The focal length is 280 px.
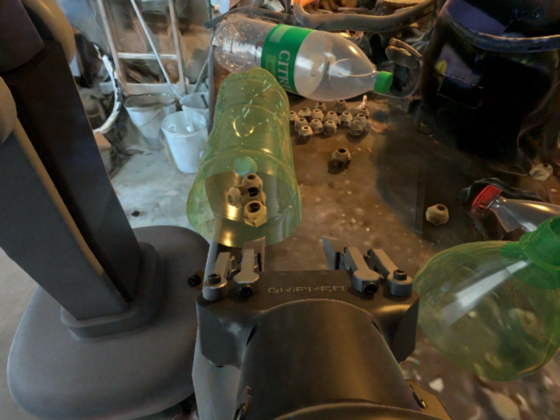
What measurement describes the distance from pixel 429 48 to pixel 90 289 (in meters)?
0.757

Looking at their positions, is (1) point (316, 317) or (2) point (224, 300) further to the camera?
(2) point (224, 300)

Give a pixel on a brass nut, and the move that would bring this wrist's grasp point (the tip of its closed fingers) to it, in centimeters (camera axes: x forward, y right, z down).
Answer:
(342, 160), offset (14.5, 7.3, -9.1)

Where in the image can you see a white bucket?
(181, 147)

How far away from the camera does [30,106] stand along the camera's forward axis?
1.135ft

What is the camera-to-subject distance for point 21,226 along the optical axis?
0.437 m

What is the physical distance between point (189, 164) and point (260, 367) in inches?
61.60

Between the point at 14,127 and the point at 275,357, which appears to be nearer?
the point at 275,357

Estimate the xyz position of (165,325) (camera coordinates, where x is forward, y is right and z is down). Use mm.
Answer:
(742, -302, 306)

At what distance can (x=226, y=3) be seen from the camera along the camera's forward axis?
0.820 meters

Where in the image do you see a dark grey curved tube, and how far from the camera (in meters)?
[362, 21], 0.487 meters

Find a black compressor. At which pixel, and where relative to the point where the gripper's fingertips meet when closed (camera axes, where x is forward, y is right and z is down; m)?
(469, 35), offset (0.104, 0.218, -0.234)

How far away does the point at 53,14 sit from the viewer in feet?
1.347

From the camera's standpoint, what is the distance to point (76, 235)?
47.9 centimetres

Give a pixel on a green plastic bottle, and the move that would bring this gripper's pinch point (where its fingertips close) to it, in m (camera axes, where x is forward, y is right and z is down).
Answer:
[265,146], offset (0.024, -0.024, -0.082)

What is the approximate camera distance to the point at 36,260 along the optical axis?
499 millimetres

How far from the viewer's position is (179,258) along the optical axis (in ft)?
2.894

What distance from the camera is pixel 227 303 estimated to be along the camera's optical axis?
0.366 feet

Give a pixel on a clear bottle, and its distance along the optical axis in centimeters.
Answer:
[309,65], 43.4 centimeters

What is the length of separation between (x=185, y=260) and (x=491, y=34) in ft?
2.800

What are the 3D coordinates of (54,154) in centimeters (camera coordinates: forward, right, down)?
(39.6, -31.9, -7.9)

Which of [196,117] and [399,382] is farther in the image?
[196,117]

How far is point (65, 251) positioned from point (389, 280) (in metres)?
0.569
